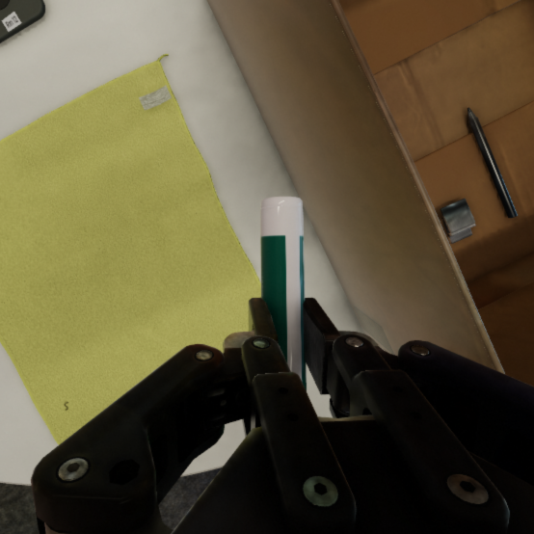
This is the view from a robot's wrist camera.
Input: In the wrist camera image, what side-to-side and up-down translation aligns the tool tip with the writing utensil near (503, 198)?
Output: 12.8 in to the right, 0.2 in up
Input: State whether the metal bracket near (454, 214) appears left or right of the gripper.
Output: right
Input: I want to know how far the metal bracket near (454, 214) is from the camera.
Output: 18.4 in
Input: Forward distance along the gripper's pointing direction, fingertips to the writing utensil near (503, 198)?
Output: 11.9 in
